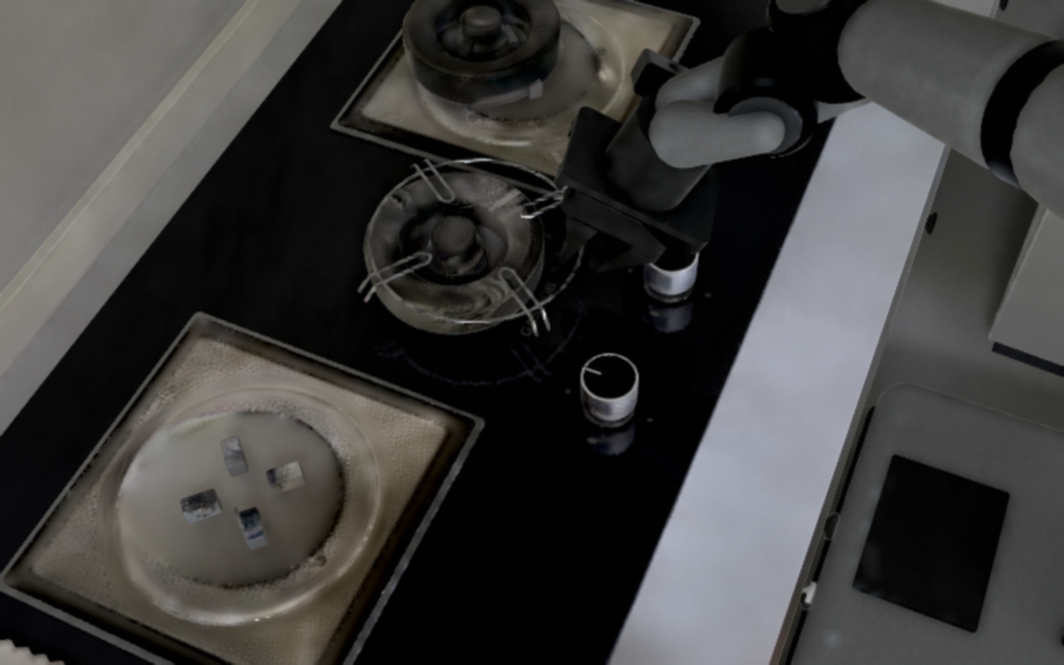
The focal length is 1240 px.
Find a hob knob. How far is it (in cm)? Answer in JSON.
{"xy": [614, 395], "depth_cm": 78.3}
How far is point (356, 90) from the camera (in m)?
0.997
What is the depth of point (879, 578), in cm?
149.7
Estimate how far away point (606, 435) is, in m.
0.807
